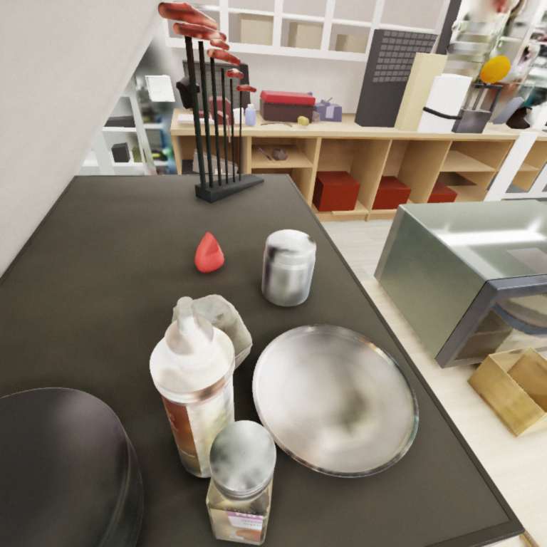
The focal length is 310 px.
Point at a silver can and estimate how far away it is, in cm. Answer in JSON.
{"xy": [297, 268], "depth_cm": 33.6}
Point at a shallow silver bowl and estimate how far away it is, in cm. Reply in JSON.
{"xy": [319, 391], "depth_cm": 27.6}
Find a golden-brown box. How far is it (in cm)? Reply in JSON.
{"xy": [508, 379], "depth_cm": 68.0}
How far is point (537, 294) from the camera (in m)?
0.661
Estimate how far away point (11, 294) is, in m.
0.354
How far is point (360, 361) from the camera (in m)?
0.299
